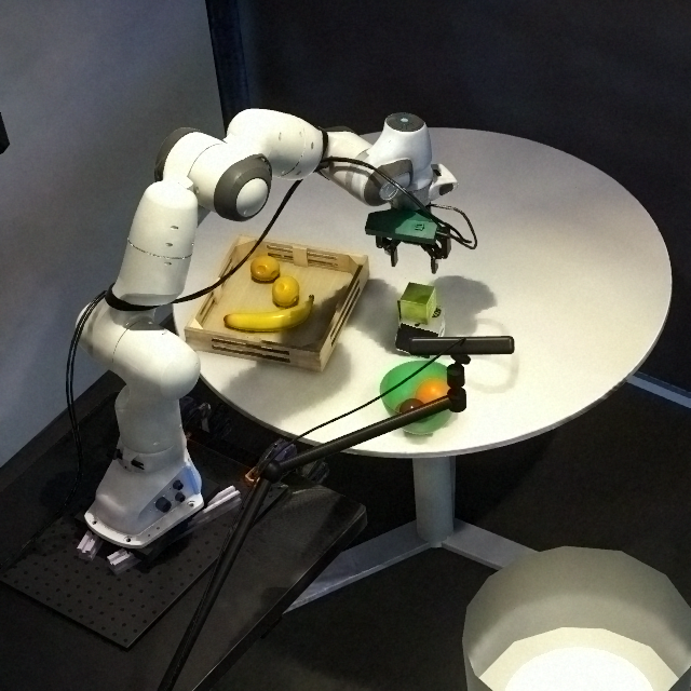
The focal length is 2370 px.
How far into the scene is the yellow round fruit located at [258, 266], counting from the camera?
Options: 18.75 m | 9.45 m | 4.76 m
4.76 m
Estimate depth: pixel [673, 220].
Options: 5.20 m | 3.56 m | 2.44 m
5.20 m
how about pixel [98, 423], is it farther than 2.2 m from the camera
Options: Yes | No
Yes
between the light green cube located at [412, 303] and pixel [530, 541] which is further from camera
Options: the light green cube located at [412, 303] | pixel [530, 541]
pixel [530, 541]
Can you measure the light green cube located at [412, 303] to the yellow round fruit located at [258, 266]?
Options: 0.40 m | 0.58 m
0.40 m
Compare the depth of pixel [416, 269] and pixel [87, 595]. Which is farther?
Options: pixel [87, 595] | pixel [416, 269]
pixel [416, 269]
In this photo, does the yellow lemon located at [288, 295] lie less than 8 m from the point the shot was taken from?
Options: No | Yes
Yes
